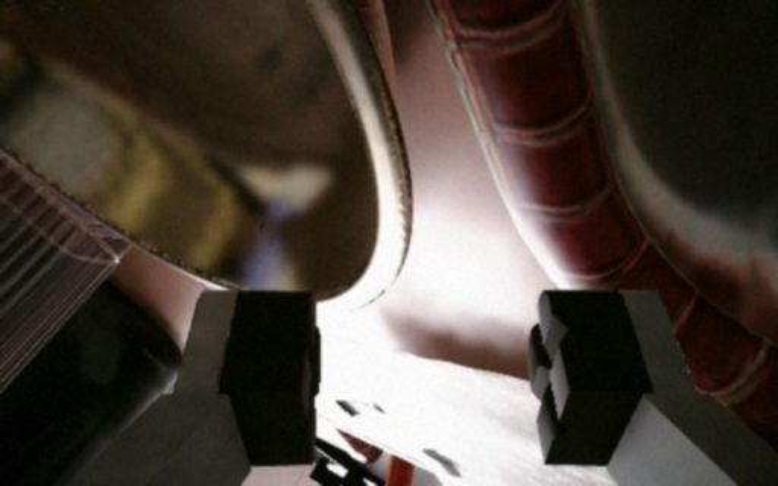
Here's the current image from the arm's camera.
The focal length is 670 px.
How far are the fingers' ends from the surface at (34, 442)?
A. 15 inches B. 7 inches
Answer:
A
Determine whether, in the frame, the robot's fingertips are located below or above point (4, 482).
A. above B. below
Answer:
A
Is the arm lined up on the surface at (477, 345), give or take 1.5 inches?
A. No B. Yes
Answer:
A
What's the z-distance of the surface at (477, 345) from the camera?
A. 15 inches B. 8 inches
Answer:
B
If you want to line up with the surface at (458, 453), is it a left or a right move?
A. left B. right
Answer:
B
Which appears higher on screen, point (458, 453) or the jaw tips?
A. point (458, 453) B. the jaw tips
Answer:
B
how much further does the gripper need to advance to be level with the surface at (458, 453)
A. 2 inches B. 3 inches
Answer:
B
